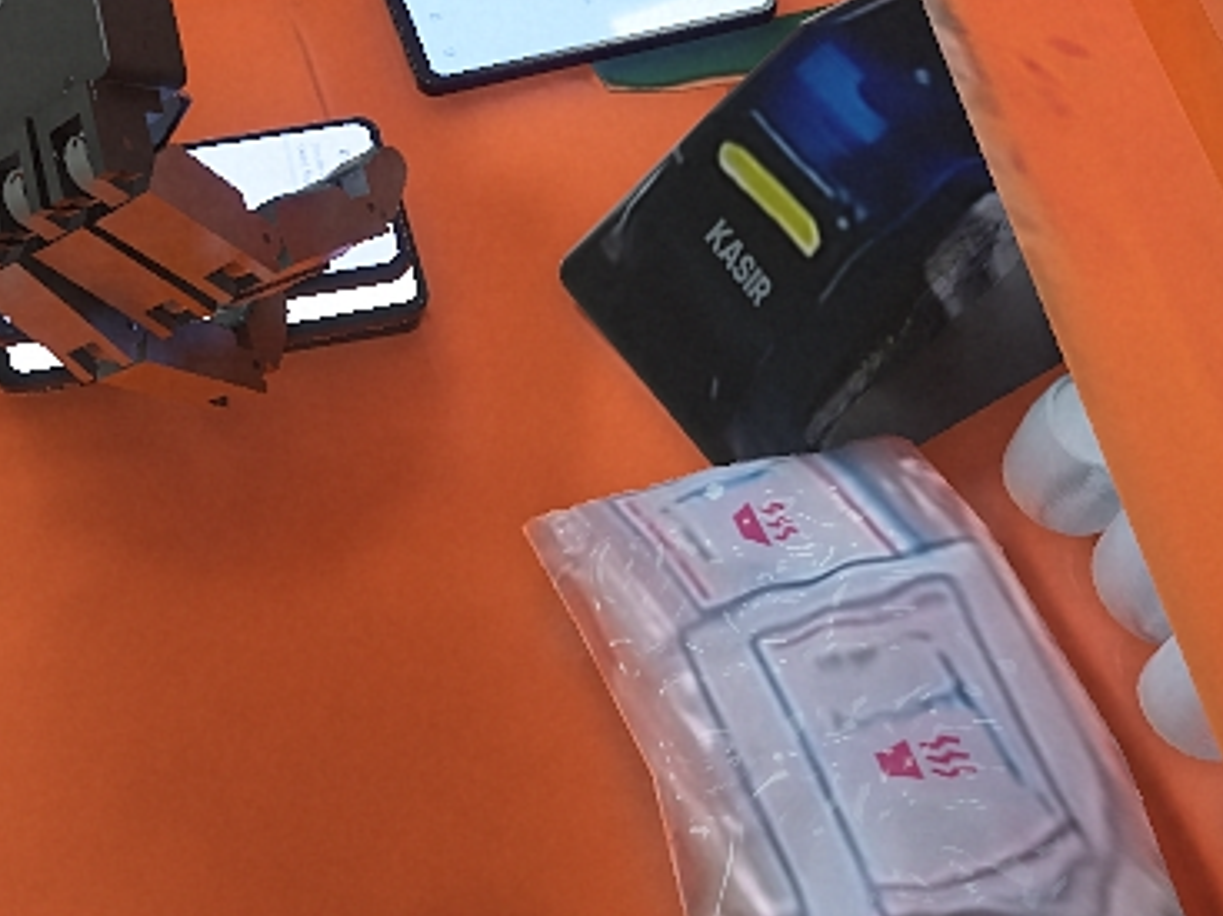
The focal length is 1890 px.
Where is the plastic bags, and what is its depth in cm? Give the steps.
Position in the image: (854, 767)
Edge pixels: (663, 817), (1065, 656)
Size in pixels = √((1065 - 663)² + (817 - 656)²) = 433 px
Real size ≈ 15.0 cm
Depth = focal length × real size / size in pixels = 1890 × 15.0 / 433 = 65.5 cm
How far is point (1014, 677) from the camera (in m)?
0.62
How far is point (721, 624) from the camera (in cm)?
63.6
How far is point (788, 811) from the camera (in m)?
0.59
